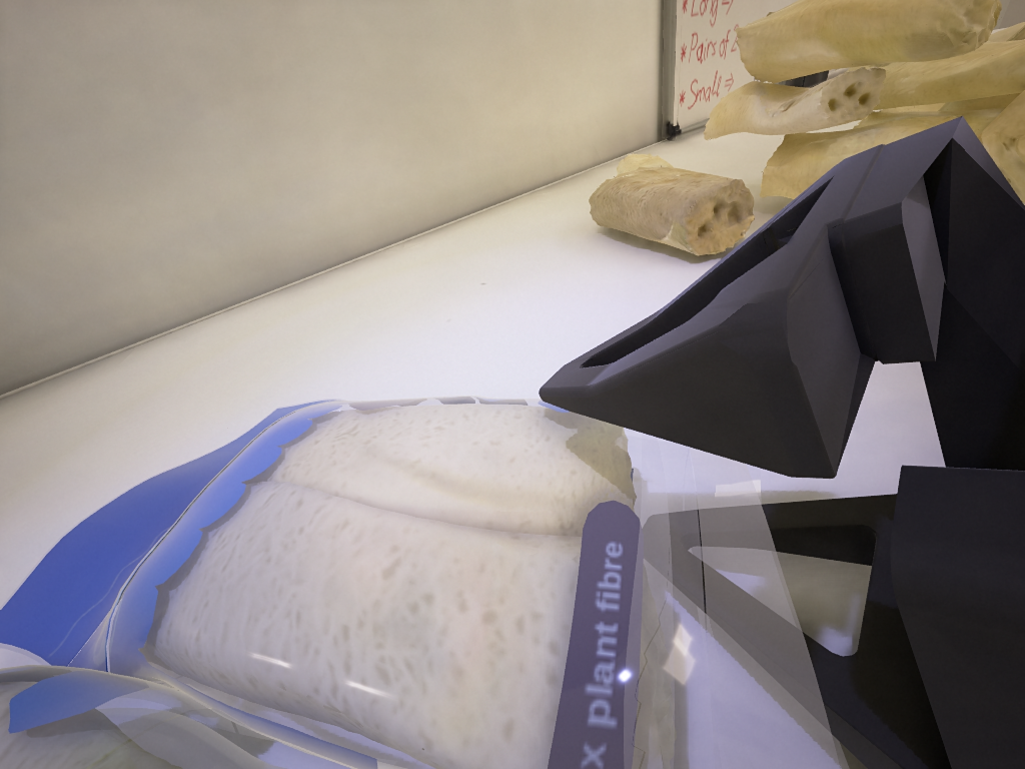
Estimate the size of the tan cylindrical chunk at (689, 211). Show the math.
True size ~ 15.3 cm
Edge pixels: (591, 194), (751, 223)
Size in the image = sqrt((751 - 591)**2 + (223 - 194)**2) = 163 px
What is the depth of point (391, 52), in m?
0.465
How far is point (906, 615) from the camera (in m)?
0.050
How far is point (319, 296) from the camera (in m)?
0.435
